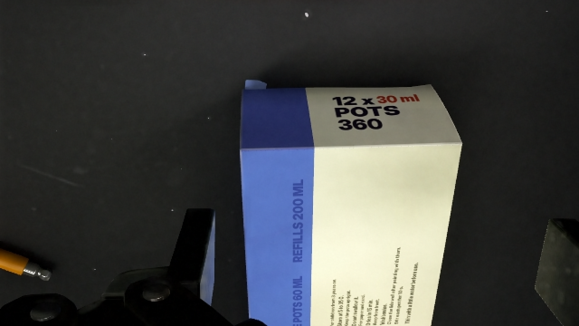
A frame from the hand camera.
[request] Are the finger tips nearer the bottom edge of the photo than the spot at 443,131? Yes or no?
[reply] Yes
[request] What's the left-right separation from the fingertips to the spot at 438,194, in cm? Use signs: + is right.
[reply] 2.8
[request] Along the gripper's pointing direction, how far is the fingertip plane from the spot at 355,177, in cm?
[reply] 3.2
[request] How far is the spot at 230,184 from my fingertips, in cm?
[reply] 9.4
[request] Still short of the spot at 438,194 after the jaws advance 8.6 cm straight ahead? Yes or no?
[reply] No
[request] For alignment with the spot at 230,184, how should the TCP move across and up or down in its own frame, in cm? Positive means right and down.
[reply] (-4.5, 2.0)
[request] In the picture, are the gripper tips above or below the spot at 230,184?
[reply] Below
